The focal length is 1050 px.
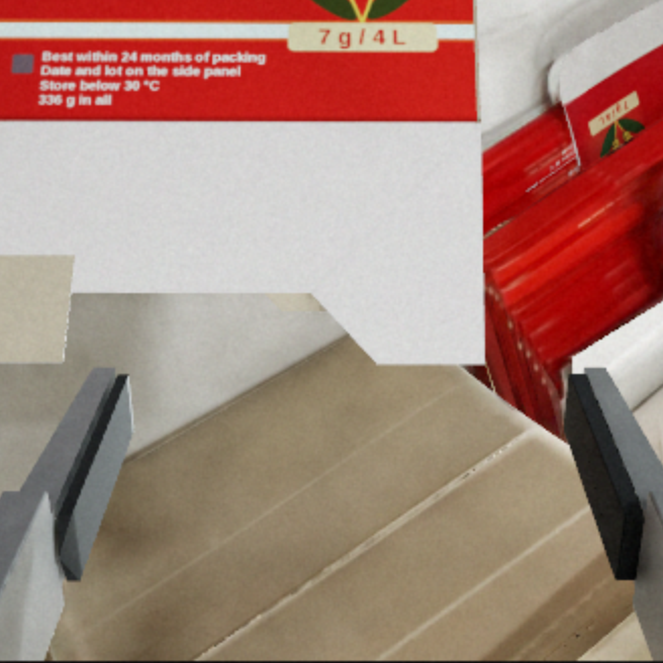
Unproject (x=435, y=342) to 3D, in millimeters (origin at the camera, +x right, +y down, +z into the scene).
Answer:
(23, 2, 236)

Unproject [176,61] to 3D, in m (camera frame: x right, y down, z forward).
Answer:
(-0.037, -0.065, 0.253)

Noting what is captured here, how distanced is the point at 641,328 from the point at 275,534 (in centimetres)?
21.0

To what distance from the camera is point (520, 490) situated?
1.416ft

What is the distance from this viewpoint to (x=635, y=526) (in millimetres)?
156

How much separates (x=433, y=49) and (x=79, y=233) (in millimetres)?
95

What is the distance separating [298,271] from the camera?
0.240 meters

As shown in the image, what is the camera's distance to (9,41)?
0.837ft

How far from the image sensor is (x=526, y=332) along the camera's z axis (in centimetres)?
52.6

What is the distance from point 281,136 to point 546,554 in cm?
22.3

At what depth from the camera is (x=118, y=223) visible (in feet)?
0.799

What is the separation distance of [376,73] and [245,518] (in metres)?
0.256

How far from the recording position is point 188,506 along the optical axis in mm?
477

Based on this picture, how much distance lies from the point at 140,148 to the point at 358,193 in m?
0.052

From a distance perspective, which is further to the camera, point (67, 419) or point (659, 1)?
point (659, 1)

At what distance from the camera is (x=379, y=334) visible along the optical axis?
0.776 ft

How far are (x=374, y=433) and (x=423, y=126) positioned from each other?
10.06 inches

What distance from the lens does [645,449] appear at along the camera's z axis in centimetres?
17.0

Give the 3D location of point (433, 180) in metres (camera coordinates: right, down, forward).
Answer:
(0.024, -0.035, 0.245)
